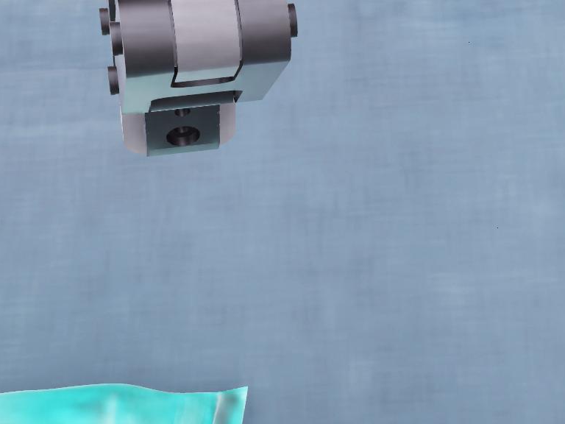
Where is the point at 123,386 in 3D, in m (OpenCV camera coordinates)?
(-0.039, 0.043, 0.477)

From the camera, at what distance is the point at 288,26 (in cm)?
27.6

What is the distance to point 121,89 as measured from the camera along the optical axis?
30.9 cm

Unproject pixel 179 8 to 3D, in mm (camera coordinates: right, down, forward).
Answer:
(-15, -29, 275)

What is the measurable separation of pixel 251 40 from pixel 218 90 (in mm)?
32

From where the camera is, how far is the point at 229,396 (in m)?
0.489

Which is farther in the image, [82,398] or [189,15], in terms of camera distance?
[82,398]

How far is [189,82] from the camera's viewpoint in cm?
29.8

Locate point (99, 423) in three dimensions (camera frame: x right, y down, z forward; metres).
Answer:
(-0.044, 0.051, 0.467)

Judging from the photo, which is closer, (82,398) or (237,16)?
(237,16)

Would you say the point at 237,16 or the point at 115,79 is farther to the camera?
the point at 115,79

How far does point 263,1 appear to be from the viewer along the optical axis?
276mm

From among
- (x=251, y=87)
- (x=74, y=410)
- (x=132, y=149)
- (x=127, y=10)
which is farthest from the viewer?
(x=74, y=410)

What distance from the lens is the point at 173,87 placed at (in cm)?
29.6

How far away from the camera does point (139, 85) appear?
289mm

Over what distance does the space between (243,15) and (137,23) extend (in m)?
0.015

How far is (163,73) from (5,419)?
8.23 inches

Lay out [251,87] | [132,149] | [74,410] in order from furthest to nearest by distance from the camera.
[74,410] > [132,149] > [251,87]

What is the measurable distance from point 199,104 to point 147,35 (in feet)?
0.177

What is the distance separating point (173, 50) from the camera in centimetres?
27.6

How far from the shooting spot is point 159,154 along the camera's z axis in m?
0.372
